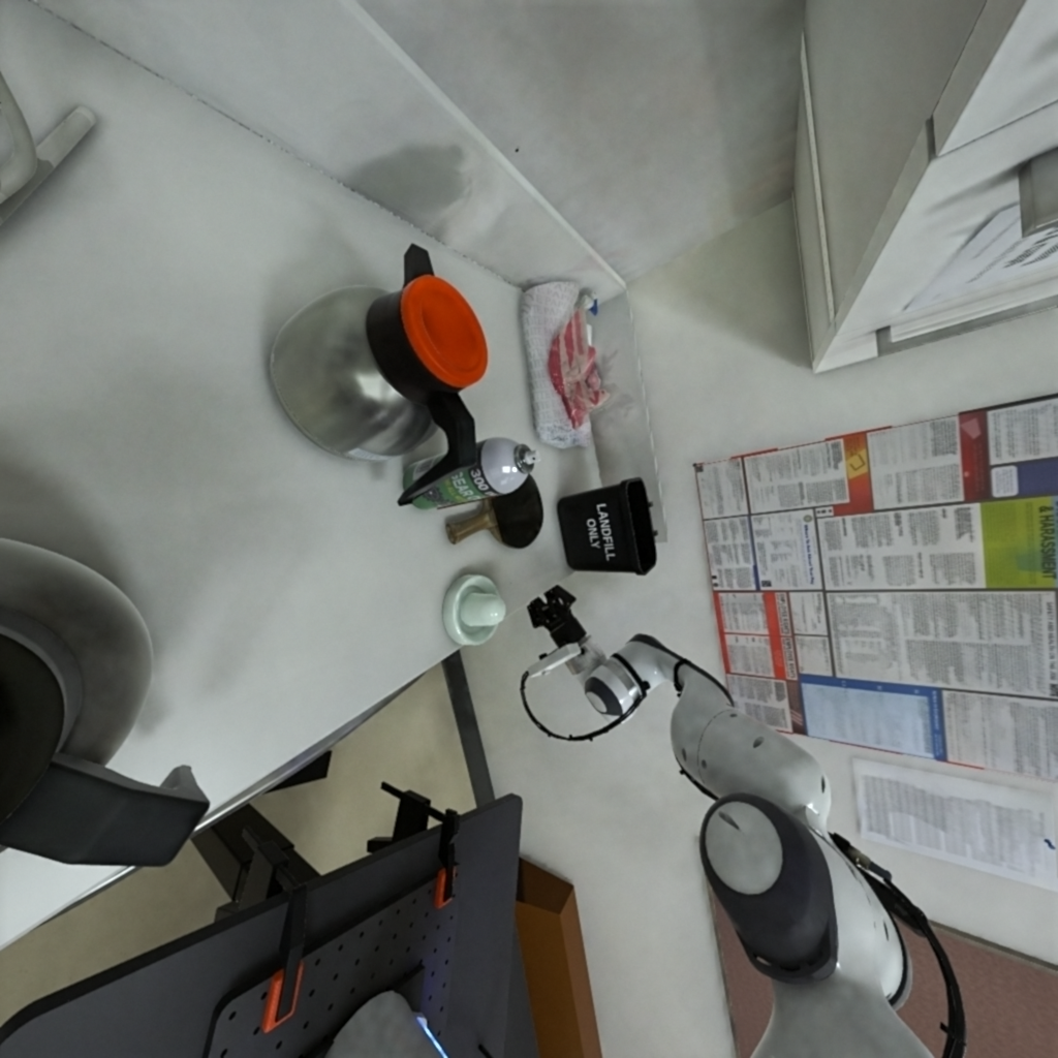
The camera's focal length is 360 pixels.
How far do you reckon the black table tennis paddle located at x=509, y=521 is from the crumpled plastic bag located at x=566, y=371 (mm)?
354
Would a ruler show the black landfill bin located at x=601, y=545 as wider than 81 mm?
yep
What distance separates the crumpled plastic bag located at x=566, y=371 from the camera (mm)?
747
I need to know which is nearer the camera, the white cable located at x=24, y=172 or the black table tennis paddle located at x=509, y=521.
white cable
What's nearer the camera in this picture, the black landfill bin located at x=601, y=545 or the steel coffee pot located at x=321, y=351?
steel coffee pot
